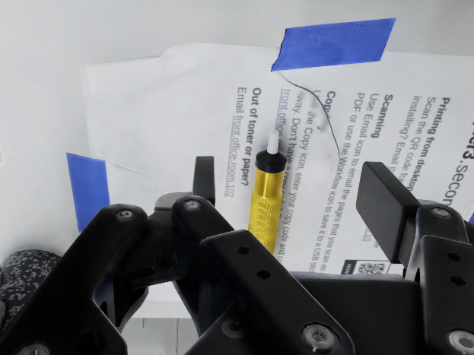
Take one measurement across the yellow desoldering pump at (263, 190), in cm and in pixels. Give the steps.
True size ~ 1.9 cm
Endpoints: (252, 189), (282, 193)
Size in pixels = sqrt((282 - 252)**2 + (193 - 189)**2) = 30 px
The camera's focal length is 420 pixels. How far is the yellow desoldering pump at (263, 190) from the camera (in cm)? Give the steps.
Depth = focal length * true size / size in pixels = 420 * 1.9 / 30 = 26.6 cm
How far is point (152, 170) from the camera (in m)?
0.273
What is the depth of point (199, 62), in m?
0.236
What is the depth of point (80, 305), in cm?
8.3
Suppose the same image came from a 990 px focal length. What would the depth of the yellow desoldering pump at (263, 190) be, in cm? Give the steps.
Depth = focal length * true size / size in pixels = 990 * 1.9 / 30 = 62.7 cm
